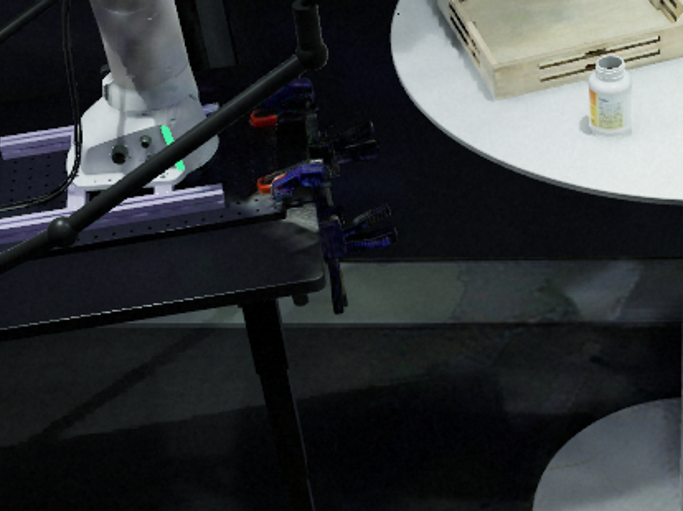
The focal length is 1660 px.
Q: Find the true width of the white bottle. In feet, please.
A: 0.2 feet
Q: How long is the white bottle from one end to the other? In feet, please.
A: 0.3 feet
